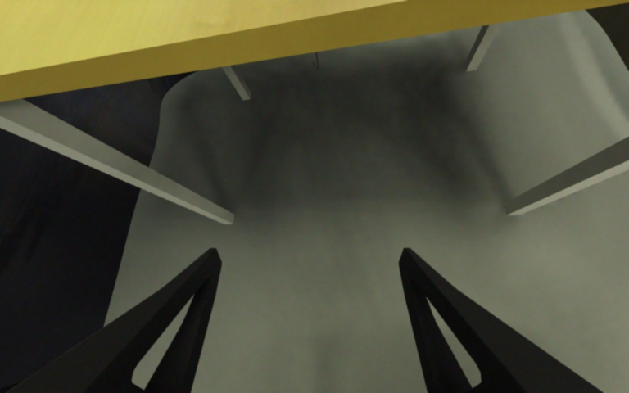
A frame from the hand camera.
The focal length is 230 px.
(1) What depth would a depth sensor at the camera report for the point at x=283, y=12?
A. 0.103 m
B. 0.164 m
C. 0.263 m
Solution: B.
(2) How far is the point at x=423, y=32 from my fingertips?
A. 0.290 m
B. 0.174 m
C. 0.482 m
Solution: B.
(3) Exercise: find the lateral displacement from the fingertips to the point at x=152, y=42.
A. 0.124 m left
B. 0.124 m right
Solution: A.
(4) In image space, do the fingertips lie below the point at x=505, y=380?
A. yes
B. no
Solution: B.
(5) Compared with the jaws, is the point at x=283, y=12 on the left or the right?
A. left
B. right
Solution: A.
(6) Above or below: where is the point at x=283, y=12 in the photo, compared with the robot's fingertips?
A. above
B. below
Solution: A.
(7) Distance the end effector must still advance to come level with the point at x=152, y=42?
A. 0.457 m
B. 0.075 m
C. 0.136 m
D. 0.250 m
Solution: C.
